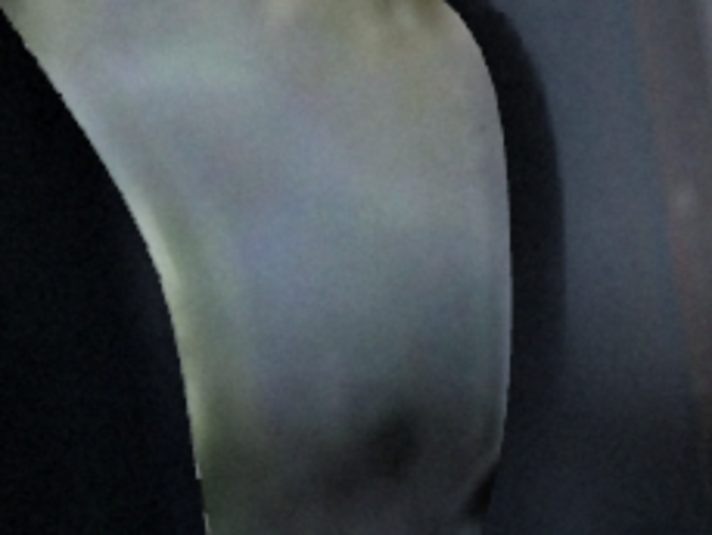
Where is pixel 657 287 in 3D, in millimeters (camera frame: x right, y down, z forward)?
(28, 2, 210)

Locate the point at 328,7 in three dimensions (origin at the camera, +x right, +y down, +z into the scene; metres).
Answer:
(-0.002, -0.021, 0.185)

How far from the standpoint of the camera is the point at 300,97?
18.3 cm

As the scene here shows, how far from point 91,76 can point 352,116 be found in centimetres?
2.2

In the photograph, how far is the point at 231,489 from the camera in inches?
7.27

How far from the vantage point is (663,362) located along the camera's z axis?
0.692 ft

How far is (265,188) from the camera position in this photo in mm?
183

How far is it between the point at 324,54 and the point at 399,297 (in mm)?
21

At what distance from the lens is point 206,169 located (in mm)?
181

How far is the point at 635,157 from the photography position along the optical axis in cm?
20.8

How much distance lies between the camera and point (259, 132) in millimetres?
182

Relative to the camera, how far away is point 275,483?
0.186 metres

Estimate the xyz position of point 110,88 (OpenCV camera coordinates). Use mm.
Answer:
(-20, -14, 179)

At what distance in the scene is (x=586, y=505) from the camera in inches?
8.29
